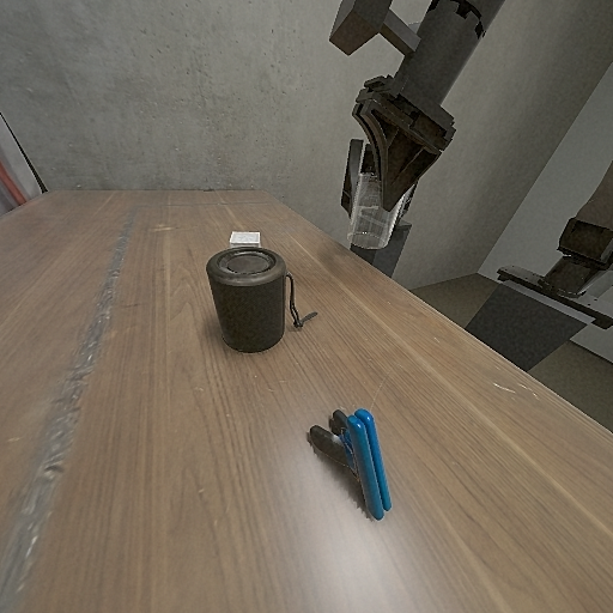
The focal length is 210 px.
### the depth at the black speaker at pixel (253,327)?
219 millimeters.

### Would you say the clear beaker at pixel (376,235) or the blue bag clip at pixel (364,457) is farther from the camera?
The clear beaker.

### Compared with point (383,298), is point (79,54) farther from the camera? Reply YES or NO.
YES.

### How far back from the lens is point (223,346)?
253 millimeters.

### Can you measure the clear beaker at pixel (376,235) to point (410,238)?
1547 millimeters.

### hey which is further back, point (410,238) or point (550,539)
Point (410,238).

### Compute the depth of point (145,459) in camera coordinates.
162 millimeters.

